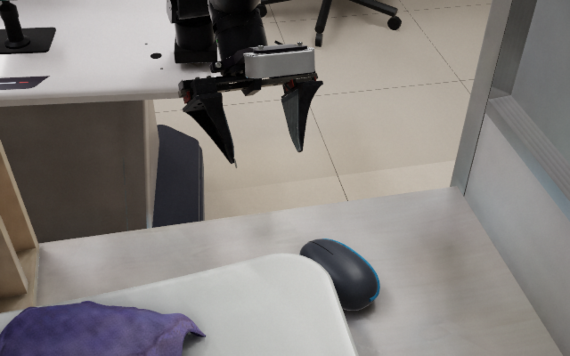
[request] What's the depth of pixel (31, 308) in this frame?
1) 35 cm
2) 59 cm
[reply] 2
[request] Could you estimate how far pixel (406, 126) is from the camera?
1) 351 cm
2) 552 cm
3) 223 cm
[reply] 3
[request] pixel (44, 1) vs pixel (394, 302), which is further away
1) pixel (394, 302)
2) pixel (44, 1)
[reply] 2
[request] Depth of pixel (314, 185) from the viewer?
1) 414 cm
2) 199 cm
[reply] 2
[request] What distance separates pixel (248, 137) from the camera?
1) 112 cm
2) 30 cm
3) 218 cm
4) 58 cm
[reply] 3
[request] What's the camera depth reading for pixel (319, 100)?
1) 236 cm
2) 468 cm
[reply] 1
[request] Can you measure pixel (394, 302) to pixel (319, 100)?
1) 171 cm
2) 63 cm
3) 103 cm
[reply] 1
